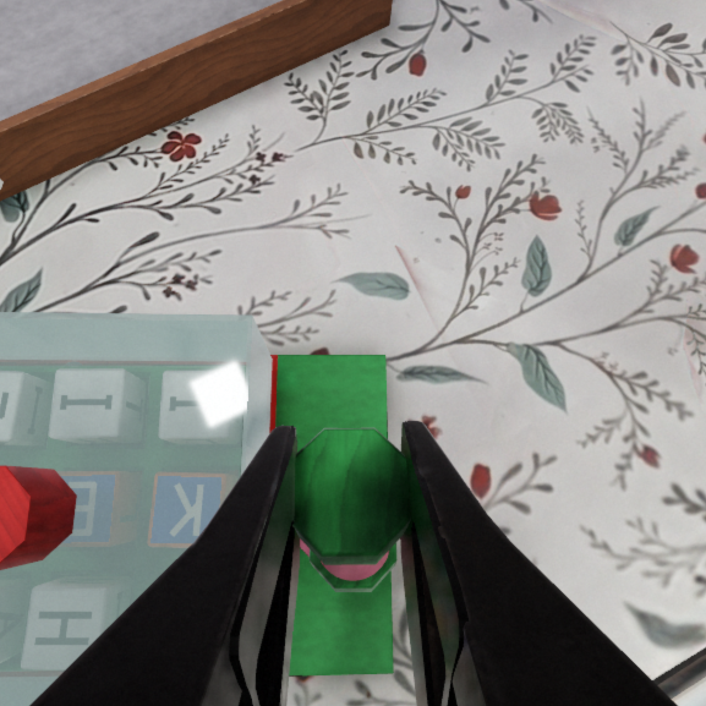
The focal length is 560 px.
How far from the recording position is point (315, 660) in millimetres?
170

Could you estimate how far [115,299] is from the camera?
0.202 m

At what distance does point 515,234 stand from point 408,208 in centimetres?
4.3

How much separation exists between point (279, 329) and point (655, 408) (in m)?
0.139

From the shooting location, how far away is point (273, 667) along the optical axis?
0.084m

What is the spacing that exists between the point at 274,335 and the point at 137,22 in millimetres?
141

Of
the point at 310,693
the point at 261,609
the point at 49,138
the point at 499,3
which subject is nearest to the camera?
the point at 261,609

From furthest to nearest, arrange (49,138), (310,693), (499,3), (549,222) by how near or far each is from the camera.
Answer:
(499,3)
(549,222)
(49,138)
(310,693)

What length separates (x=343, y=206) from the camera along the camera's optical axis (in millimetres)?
215

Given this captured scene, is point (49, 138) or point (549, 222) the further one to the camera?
point (549, 222)

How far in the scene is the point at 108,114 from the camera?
19.9 centimetres

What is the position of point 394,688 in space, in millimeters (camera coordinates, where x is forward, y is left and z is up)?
(175, -13, -105)

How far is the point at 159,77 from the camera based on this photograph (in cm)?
19.6

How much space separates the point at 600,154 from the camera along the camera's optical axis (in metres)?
0.224

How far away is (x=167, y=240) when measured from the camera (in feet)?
0.684

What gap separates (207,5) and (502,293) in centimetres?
16.7

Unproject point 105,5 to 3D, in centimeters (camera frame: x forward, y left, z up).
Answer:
(22.5, 10.0, 14.1)

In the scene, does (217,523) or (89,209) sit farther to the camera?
(89,209)

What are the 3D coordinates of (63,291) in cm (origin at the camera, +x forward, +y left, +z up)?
(20.2, 10.5, 2.2)

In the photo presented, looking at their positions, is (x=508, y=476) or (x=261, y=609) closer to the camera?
(x=261, y=609)

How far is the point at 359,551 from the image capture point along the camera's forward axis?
0.090 m

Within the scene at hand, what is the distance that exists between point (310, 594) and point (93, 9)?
0.238 m

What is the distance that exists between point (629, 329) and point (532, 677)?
18.5 centimetres
